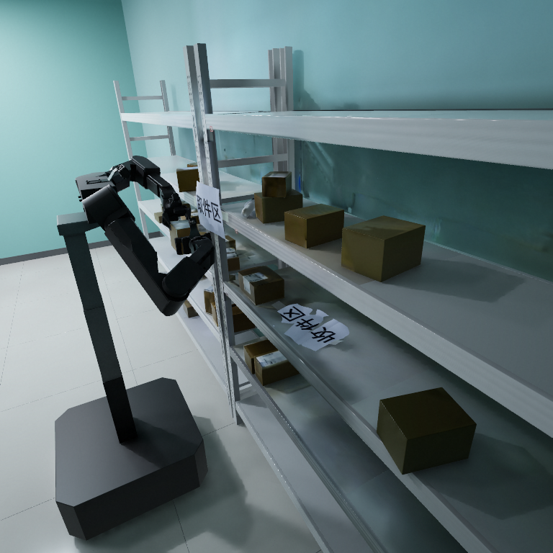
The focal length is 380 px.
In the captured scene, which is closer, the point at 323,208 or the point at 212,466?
the point at 323,208

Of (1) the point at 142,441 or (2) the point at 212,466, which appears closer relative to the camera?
(1) the point at 142,441

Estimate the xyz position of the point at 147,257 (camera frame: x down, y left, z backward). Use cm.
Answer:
(-5.9, 39.7, -117.3)

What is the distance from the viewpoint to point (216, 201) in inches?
60.84

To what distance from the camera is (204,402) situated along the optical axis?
2309mm

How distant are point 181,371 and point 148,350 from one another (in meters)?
0.401

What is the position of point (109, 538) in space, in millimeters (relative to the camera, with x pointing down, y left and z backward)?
(1104, 704, -1596)

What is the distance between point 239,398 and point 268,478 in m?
0.425

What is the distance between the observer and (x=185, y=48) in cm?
143.5

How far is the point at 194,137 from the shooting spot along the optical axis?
1.582m

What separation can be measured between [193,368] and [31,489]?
1074mm

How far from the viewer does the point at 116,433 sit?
5.887 ft

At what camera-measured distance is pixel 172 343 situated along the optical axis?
2898 mm

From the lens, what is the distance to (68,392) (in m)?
2.440

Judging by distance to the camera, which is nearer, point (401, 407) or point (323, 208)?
point (401, 407)

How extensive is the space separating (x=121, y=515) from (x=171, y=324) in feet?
5.545

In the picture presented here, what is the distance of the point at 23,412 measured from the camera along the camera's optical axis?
2.284 metres
